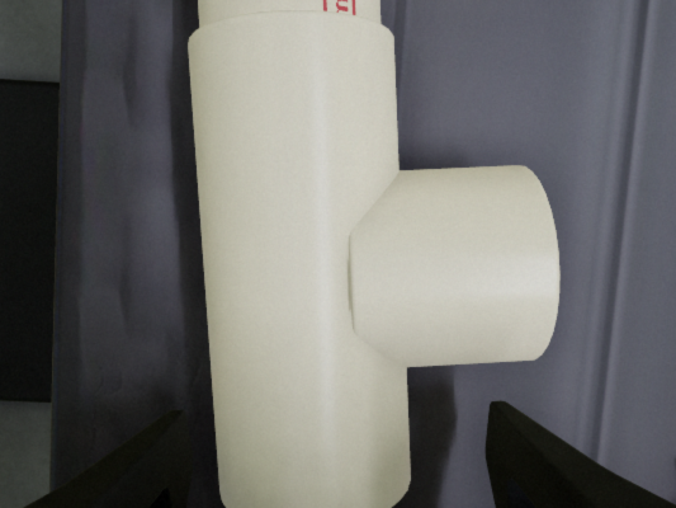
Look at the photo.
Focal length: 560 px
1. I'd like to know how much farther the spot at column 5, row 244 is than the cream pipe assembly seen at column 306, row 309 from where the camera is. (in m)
0.260 m
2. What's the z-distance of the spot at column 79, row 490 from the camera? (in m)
0.076 m
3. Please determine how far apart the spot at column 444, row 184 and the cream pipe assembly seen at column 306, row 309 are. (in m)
0.031 m
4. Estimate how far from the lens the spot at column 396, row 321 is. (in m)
0.090 m
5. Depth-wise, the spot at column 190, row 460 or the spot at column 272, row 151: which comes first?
the spot at column 272, row 151
